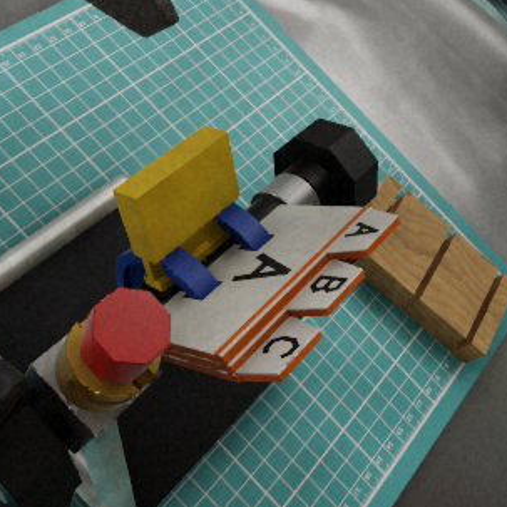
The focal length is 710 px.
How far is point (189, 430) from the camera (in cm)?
30.0
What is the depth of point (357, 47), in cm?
45.4
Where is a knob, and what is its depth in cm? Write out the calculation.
Position in the image: (323, 141)
Opposite edges: (291, 139), (378, 191)
Apparent size = sqrt((378 - 291)^2 + (191 - 139)^2) = 101 px
True size: about 4.0 cm
Distance = focal length * true size / apparent size = 710 * 4.0 / 101 = 28.1 cm
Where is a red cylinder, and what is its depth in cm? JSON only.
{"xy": [122, 337], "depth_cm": 15.9}
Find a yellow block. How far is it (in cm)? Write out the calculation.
Position in the image: (203, 174)
Opposite edges: (131, 245), (235, 172)
Apparent size = sqrt((235 - 131)^2 + (245 - 172)^2) = 127 px
True size: about 4.1 cm
Distance = focal length * true size / apparent size = 710 * 4.1 / 127 = 22.9 cm
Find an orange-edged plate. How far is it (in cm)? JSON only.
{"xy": [211, 325], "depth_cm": 19.4}
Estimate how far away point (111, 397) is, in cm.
17.2
